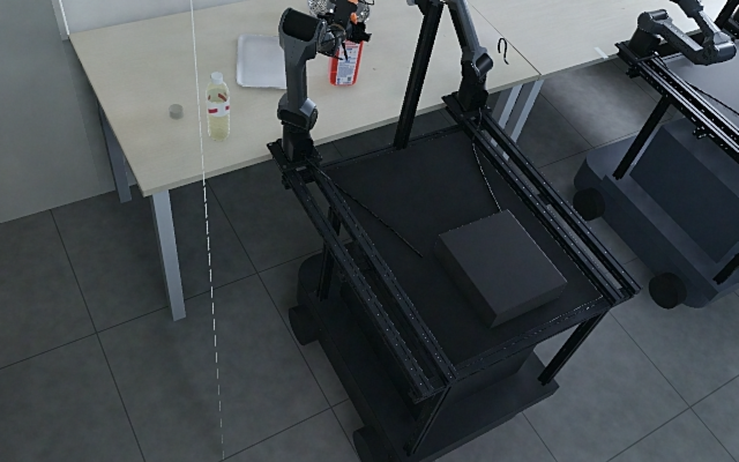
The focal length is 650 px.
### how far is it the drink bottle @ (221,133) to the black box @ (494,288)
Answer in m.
0.86 m.

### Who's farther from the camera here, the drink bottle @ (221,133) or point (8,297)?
Point (8,297).

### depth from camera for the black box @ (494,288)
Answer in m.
1.60 m.

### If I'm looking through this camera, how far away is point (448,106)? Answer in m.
2.06 m.

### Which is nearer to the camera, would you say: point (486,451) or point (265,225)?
Point (486,451).

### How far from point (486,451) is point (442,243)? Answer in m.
0.92 m.

